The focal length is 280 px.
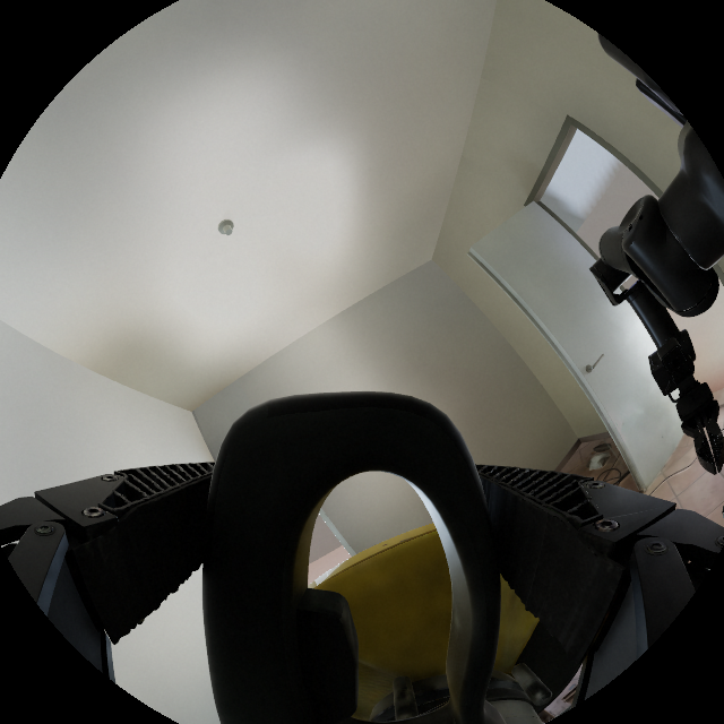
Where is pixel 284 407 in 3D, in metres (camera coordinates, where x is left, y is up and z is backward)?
(0.018, -0.011, -0.063)

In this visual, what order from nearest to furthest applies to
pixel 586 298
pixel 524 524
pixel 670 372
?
pixel 524 524 < pixel 670 372 < pixel 586 298

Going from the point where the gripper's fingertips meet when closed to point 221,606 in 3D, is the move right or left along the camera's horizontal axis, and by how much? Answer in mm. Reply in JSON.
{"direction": "left", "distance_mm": 32}

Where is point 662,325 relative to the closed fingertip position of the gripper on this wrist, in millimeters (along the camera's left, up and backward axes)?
(-646, 130, -243)

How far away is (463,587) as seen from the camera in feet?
0.18

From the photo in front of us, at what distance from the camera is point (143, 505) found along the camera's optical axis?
41 millimetres

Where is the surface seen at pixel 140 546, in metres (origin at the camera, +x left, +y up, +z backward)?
(0.046, -0.039, -0.036)

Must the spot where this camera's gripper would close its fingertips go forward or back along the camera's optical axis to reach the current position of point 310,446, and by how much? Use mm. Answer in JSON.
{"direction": "back", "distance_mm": 42}

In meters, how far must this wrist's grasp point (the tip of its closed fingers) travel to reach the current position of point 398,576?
0.08

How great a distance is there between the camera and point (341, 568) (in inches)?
5.41

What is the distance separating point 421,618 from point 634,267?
461 millimetres

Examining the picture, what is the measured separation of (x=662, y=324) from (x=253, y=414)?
2.394 feet

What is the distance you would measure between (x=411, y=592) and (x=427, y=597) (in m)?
0.01

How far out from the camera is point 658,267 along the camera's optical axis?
0.17 m

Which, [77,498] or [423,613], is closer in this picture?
[77,498]

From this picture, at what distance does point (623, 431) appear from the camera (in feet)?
3.72

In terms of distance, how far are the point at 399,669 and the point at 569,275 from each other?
197.6 centimetres

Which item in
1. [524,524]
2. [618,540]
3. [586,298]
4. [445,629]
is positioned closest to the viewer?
[618,540]

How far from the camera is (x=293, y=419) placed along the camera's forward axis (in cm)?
6.1

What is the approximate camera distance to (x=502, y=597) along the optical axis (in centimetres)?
11.8

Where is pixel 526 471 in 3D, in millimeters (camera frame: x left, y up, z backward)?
(-53, -35, -74)

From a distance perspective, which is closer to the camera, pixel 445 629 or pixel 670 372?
pixel 445 629

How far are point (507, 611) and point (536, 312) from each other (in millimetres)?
1655

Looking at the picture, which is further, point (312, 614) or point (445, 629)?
point (445, 629)

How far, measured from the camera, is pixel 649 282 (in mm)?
229

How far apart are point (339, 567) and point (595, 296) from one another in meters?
1.99

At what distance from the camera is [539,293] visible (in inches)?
55.80
